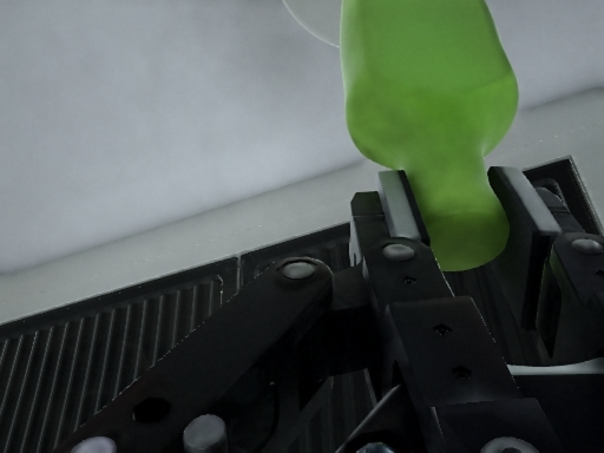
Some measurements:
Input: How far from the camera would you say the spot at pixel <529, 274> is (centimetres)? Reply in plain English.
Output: Its depth is about 13.7 centimetres.
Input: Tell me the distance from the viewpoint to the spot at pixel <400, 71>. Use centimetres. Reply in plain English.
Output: 16.7 centimetres, roughly.
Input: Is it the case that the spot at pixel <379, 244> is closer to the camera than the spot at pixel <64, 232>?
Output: Yes
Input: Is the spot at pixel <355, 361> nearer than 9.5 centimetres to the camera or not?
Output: No
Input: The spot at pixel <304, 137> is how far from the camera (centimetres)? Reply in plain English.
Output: It's about 42.0 centimetres away.
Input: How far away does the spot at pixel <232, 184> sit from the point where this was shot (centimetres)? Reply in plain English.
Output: Estimated at 44.6 centimetres.
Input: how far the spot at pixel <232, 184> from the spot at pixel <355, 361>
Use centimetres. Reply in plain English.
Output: About 33.1 centimetres, straight-line.
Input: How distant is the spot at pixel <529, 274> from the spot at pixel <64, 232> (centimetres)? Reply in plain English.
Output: roughly 39.4 centimetres
